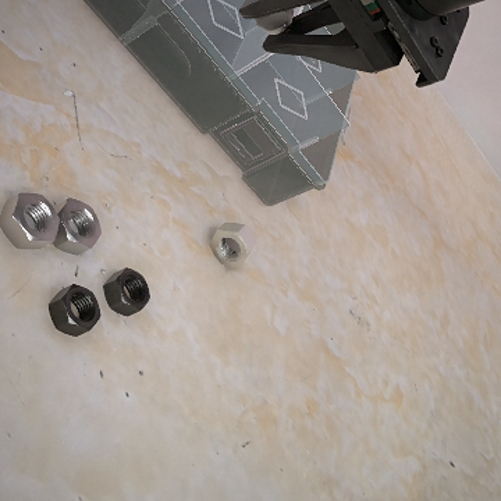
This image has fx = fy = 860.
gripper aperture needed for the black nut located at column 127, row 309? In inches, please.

0.9

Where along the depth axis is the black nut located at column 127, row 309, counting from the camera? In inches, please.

16.9

